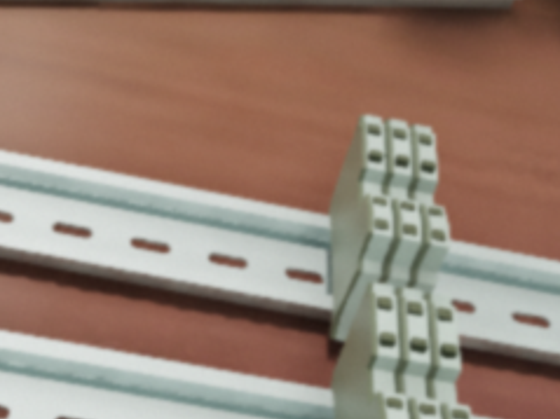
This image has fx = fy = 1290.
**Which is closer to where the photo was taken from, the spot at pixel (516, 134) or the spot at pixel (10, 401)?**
Closer: the spot at pixel (10, 401)

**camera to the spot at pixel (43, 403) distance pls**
The depth is 27.5 centimetres.

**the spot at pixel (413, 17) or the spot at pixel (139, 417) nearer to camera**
The spot at pixel (139, 417) is in front.

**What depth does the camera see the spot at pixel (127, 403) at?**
About 28.1 centimetres from the camera.

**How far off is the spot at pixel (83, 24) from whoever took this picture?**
About 39.2 centimetres from the camera.

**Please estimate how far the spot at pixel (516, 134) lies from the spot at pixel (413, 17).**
approx 6.4 centimetres

